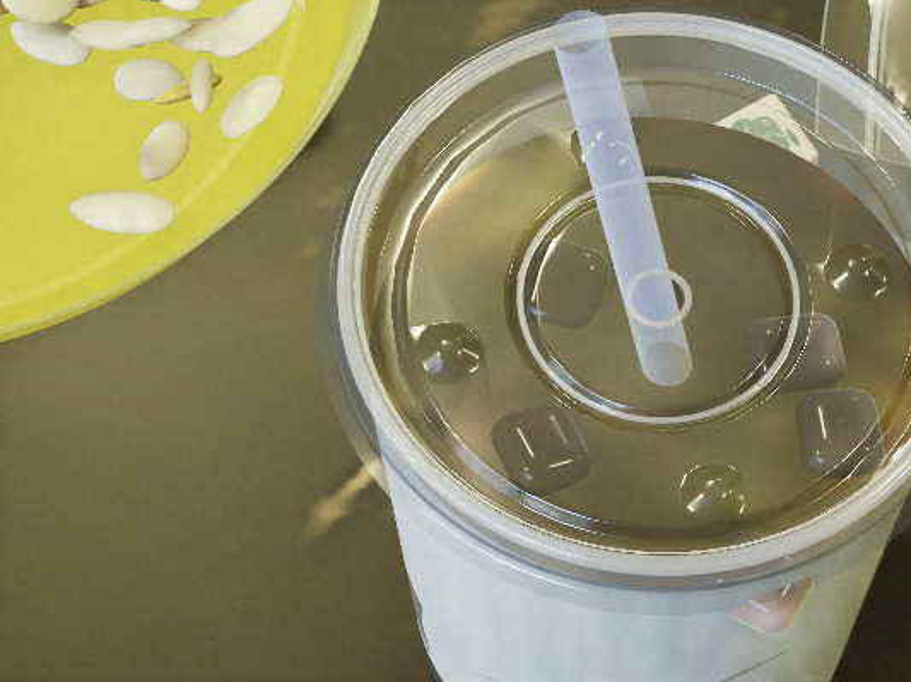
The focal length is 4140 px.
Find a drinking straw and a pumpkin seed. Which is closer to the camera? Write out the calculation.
Drinking straw: pixel (619, 168), depth ≈ 54.6 cm
Pumpkin seed: pixel (158, 209), depth ≈ 75.0 cm
Depths: 54.6 < 75.0
Closer: drinking straw
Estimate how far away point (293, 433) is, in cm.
73.3
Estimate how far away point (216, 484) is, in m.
0.73
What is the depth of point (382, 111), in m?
0.77
